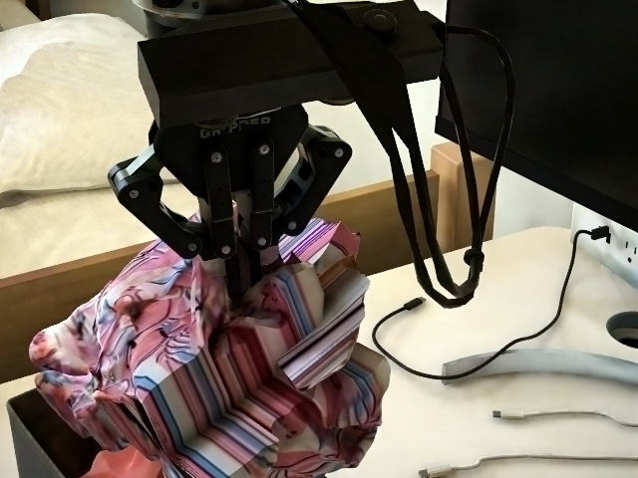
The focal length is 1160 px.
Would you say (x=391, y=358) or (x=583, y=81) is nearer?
(x=583, y=81)

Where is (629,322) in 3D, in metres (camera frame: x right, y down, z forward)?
(0.318, 0.085, 1.185)

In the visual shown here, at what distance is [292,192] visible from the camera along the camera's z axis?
2.124 feet

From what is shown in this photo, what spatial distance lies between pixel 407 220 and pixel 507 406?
2.022 feet

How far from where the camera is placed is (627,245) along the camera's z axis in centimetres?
119.7

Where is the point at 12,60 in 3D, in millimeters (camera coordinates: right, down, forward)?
(-564, -329, 2127)

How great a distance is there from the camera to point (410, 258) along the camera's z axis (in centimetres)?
136.7

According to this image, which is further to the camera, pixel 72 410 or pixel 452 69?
pixel 452 69

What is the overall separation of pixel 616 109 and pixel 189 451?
0.481m

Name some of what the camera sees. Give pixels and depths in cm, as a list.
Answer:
- black cable [413,303]: 118.4 cm
- white cable [506,414]: 102.6 cm

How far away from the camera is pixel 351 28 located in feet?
1.407

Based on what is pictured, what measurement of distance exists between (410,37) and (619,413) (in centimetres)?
62.3

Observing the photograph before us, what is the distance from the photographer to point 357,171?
1836 millimetres

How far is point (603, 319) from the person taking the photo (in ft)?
3.834

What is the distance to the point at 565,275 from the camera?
1243 mm

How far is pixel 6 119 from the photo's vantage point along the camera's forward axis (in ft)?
6.621

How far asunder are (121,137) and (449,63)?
3.454 feet

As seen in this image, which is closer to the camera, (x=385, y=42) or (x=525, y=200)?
(x=385, y=42)
